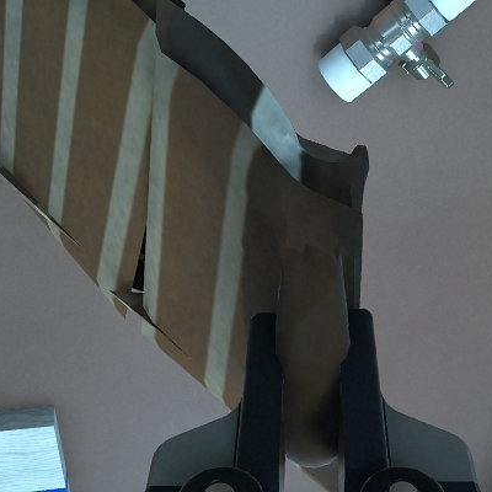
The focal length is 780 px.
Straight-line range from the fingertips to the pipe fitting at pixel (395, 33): 329 millimetres.
